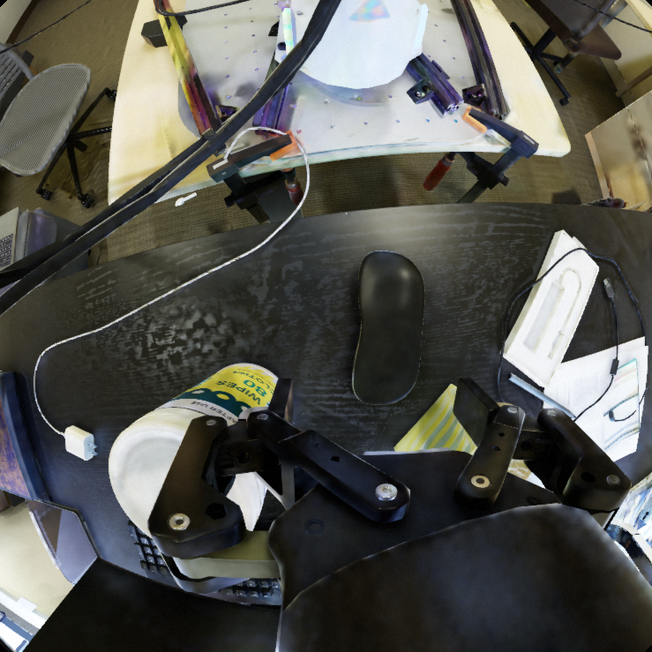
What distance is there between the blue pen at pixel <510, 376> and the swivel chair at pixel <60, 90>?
63.9 inches

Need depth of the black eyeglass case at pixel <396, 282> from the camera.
12.5 inches

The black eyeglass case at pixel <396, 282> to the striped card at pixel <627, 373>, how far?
18.4 inches

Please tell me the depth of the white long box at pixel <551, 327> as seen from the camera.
13.8 inches

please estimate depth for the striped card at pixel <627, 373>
14.2 inches

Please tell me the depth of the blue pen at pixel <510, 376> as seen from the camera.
14.2 inches

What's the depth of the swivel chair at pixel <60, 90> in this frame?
25.5 inches

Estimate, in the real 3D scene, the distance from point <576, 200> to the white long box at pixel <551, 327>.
50.4 inches

